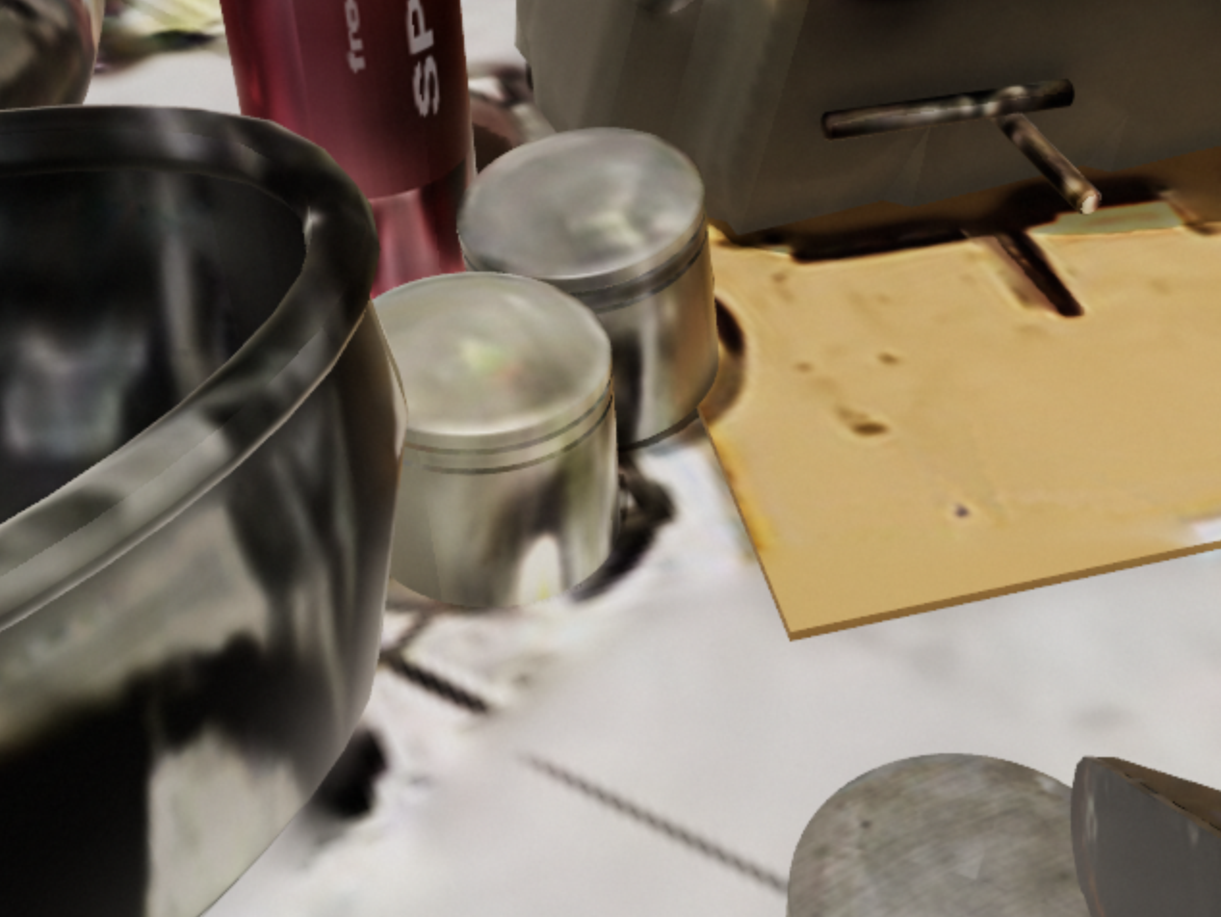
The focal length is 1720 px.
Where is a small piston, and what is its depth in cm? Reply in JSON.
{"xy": [559, 220], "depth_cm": 37.9}
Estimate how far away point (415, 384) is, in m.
0.342
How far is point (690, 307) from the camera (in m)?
0.392
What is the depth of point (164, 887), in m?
0.277
